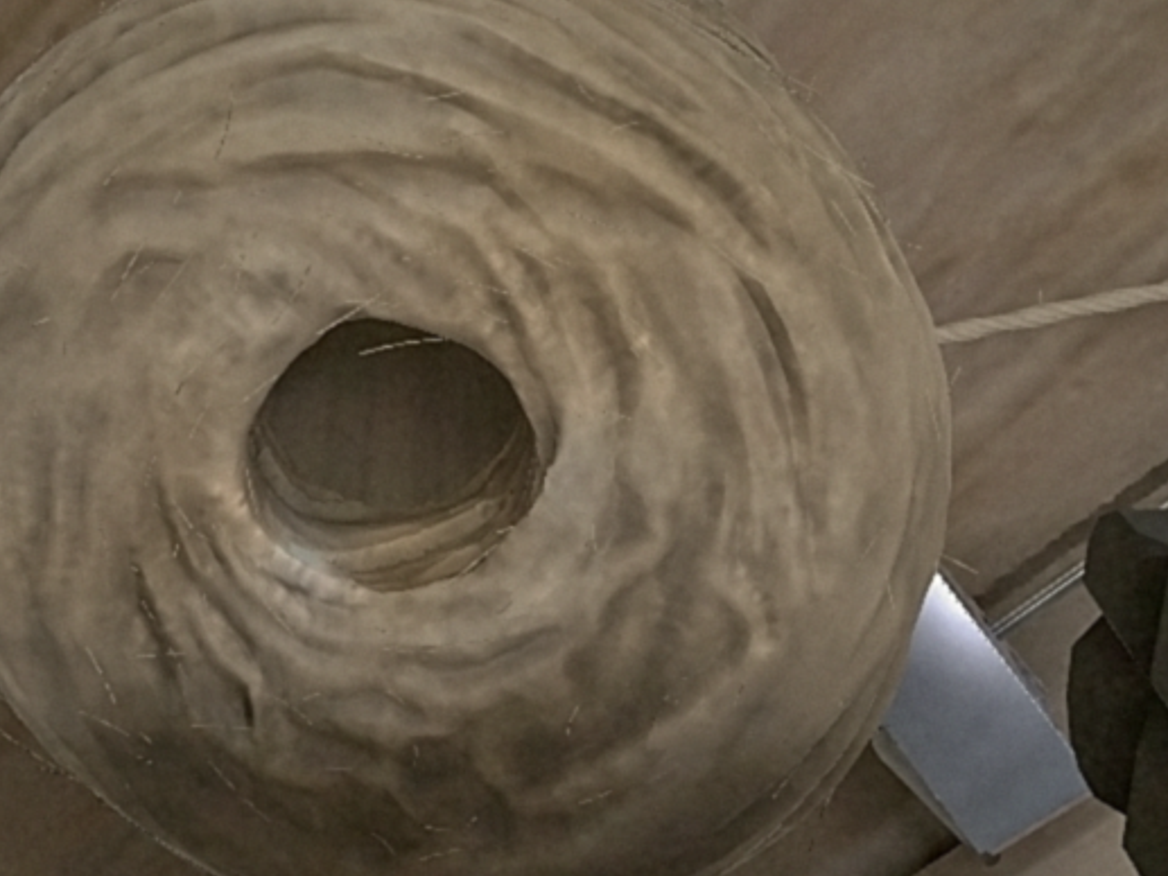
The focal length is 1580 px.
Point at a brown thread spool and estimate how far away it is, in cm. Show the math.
Location: (448, 290)
Endpoints: (91, 22), (781, 836)
Span in the image = sqrt((781 - 91)^2 + (836 - 22)^2) = 1067 px
Actual span: about 6.4 cm
Depth = focal length * actual span / span in the image = 1580 * 6.4 / 1067 = 9.5 cm
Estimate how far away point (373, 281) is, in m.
0.088
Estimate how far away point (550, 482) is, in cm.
9.3
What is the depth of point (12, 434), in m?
0.090
